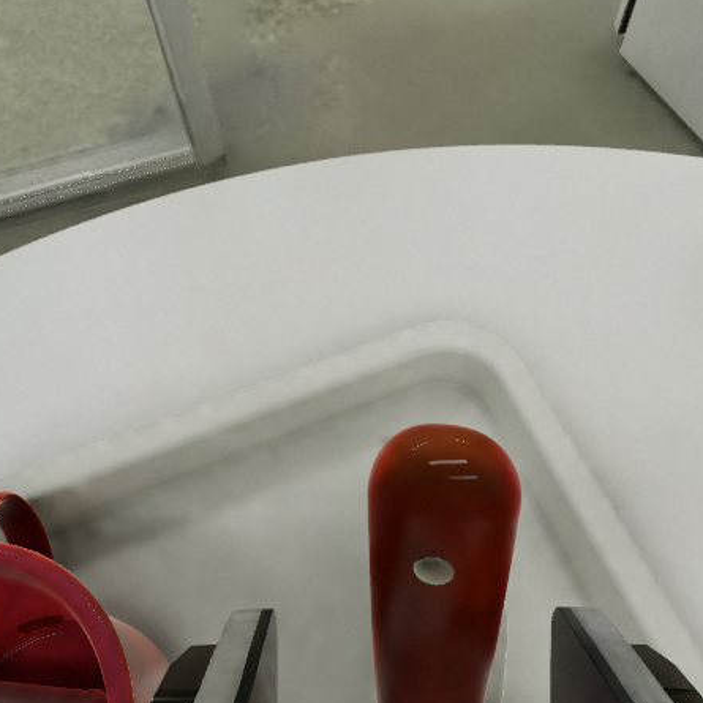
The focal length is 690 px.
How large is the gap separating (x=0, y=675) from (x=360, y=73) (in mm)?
1447

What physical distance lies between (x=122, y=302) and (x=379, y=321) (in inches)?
4.50

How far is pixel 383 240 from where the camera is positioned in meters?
0.317

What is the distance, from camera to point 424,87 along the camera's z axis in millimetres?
1448

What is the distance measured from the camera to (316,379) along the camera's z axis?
249 millimetres

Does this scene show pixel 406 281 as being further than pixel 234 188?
No

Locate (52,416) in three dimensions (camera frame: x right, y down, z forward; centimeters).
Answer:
(-11.9, 2.5, 27.9)

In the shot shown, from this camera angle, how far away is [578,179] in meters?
0.332

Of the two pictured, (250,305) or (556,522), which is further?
(250,305)

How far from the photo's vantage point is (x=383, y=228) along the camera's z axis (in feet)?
1.053

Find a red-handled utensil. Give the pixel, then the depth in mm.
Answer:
[457, 485], 77 mm

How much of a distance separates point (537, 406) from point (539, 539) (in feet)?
0.150

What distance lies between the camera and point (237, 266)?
0.313 metres

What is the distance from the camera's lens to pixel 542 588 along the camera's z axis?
23.5 cm

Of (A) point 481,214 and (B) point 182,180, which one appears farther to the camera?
(B) point 182,180

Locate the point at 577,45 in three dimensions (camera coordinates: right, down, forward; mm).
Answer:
(507, -692, 1503)

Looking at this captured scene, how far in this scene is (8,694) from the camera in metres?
0.193

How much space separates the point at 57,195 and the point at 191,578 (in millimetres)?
1210
